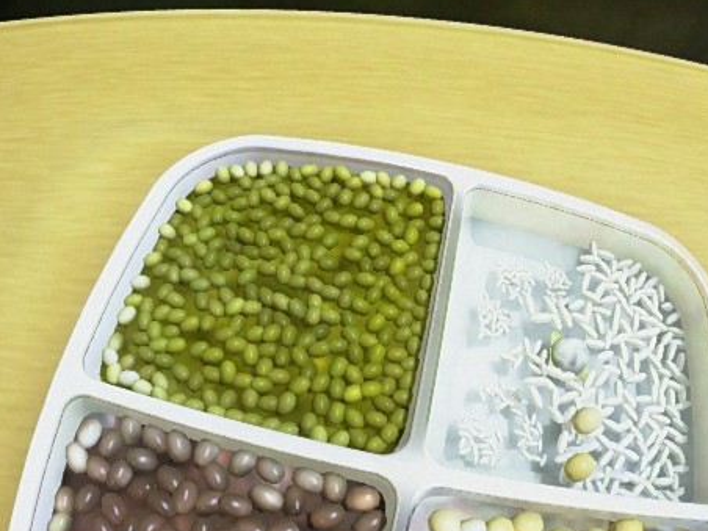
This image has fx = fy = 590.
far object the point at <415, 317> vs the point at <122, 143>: the point at <122, 143>
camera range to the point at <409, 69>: 20.9 centimeters
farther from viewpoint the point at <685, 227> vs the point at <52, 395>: the point at <685, 227>
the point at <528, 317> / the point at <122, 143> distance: 14.1 centimeters
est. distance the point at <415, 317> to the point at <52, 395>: 8.8 centimeters
